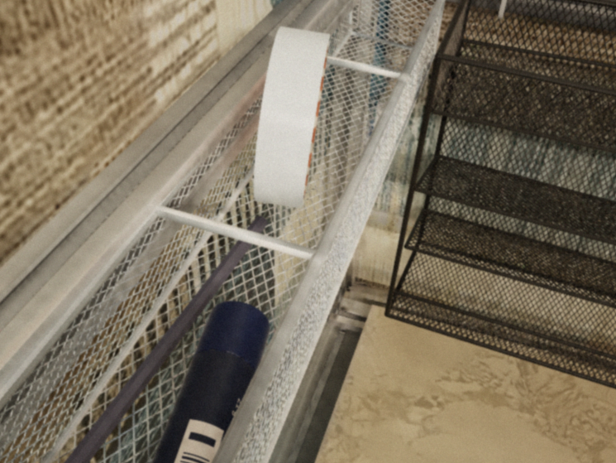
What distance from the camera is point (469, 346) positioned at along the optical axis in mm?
675

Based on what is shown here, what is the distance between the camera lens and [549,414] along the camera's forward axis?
614mm

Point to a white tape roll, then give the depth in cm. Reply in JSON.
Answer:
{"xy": [284, 79], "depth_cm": 25.8}

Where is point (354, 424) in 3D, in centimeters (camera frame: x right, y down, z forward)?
(4.6, 19.3, 60.0)

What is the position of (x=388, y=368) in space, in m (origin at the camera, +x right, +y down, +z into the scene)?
(0.087, 0.148, 0.651)

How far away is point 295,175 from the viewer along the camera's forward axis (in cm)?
26.9

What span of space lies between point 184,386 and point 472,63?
27.1 cm

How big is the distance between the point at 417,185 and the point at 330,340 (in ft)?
1.043

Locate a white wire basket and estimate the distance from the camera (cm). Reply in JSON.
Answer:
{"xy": [395, 113], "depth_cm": 34.6}

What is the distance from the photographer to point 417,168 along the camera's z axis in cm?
45.0

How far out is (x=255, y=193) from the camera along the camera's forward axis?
0.285 meters

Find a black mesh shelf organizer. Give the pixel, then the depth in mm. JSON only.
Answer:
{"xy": [444, 55], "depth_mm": 379}

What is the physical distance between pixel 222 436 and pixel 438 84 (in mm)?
286

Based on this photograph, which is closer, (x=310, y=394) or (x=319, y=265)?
(x=319, y=265)

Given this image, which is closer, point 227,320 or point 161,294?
point 227,320

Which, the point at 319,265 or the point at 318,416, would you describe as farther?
the point at 318,416

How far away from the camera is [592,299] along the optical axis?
1.584ft

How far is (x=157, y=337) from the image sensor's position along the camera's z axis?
250 millimetres

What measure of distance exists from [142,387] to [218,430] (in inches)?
1.73

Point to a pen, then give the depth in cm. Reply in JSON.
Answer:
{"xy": [90, 447], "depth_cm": 20.5}

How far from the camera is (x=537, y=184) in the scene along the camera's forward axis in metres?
0.559
